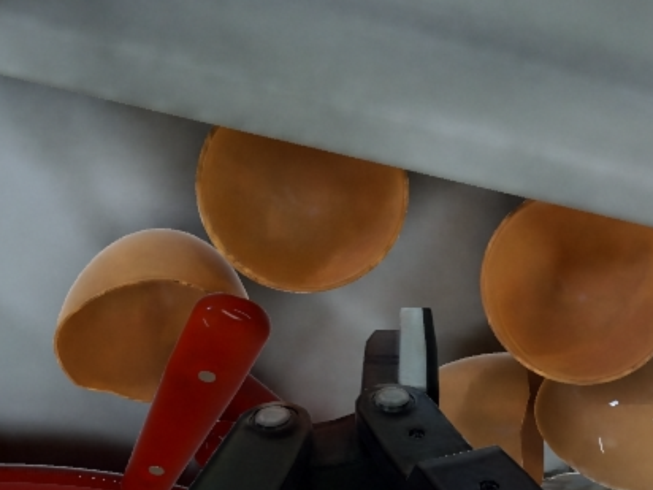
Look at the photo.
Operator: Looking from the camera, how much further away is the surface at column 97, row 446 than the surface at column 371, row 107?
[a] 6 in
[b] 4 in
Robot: [b]
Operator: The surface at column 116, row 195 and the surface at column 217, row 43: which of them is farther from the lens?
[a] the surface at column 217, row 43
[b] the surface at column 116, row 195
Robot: [b]
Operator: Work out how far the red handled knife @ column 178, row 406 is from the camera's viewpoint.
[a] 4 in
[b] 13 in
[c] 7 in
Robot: [c]
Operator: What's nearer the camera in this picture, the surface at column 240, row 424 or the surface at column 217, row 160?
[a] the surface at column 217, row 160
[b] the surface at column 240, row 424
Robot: [b]
